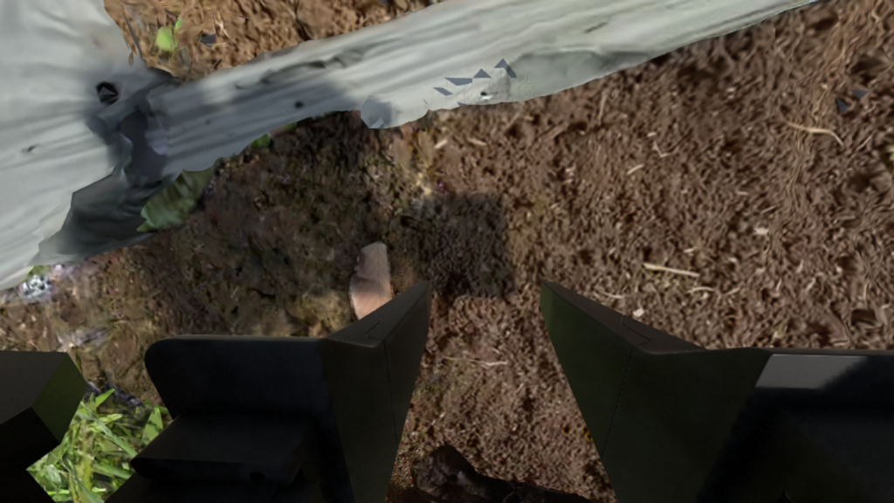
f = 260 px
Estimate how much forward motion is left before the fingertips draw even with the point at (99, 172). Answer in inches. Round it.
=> Ignoring sideways offset, the point at (99, 172) is ahead of the fingertips along the gripper's axis by 1 inch.
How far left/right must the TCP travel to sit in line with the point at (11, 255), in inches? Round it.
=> Seen from the wrist camera, the point at (11, 255) is offset from the fingertips by 10 inches to the left.
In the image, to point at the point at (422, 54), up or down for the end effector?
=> Aiming the end effector at the point at (422, 54) requires, in the camera image, a move up.
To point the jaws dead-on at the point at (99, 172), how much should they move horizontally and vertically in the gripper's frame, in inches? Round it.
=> Aligning the claw with the point at (99, 172) in the end effector's frame takes 8 inches to the left and 2 inches up.
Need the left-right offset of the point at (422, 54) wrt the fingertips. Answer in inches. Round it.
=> The horizontal offset in the image from the tool tip to the point at (422, 54) is 1 inch to the left.
